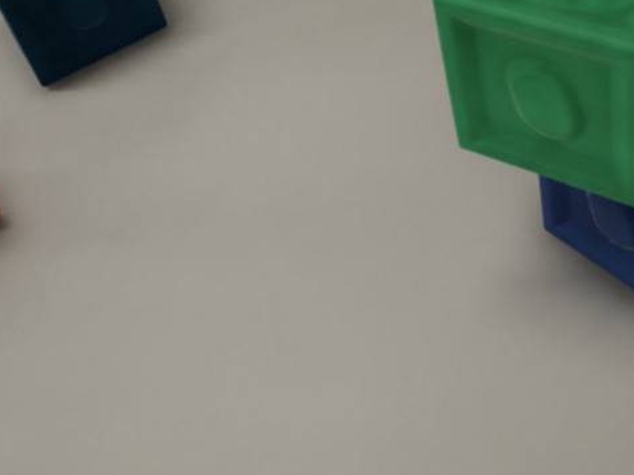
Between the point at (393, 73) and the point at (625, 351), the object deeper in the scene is the point at (393, 73).
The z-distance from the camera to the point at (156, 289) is 374 mm.
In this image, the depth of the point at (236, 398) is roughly 342 mm.
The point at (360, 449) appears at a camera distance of 323 mm.
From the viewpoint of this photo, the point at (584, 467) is 306 mm away.
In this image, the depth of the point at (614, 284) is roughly 339 mm.
